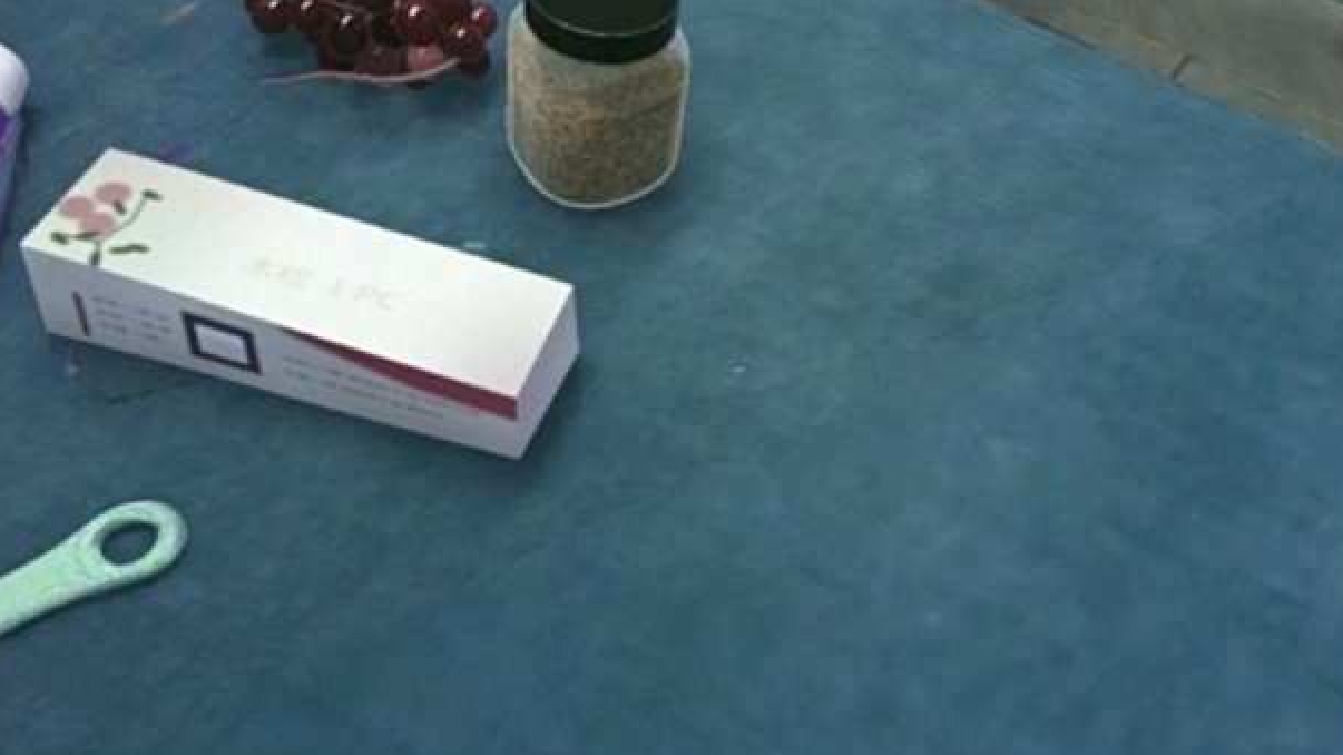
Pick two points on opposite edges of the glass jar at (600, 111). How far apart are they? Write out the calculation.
True span ~ 7.7 cm
Edges: (507, 98), (681, 123)
Span in the image = sqrt((681 - 507)**2 + (123 - 98)**2) = 176 px
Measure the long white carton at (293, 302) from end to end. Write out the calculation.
True span ~ 19.9 cm
Edges: (38, 227), (561, 381)
Span in the image = sqrt((561 - 38)**2 + (381 - 227)**2) = 545 px
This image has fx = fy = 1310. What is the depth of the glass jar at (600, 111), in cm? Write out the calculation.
Depth = focal length * true span / span in the image = 1310 * 7.7 / 176 = 57.3 cm
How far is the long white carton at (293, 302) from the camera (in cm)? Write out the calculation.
Depth = focal length * true span / span in the image = 1310 * 19.9 / 545 = 47.8 cm
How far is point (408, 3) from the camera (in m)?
0.602
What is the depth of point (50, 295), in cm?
49.5
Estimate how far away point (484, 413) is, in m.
0.489
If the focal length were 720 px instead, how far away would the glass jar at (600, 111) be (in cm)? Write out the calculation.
Depth = focal length * true span / span in the image = 720 * 7.7 / 176 = 31.5 cm
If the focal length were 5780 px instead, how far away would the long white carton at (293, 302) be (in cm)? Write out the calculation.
Depth = focal length * true span / span in the image = 5780 * 19.9 / 545 = 211.0 cm
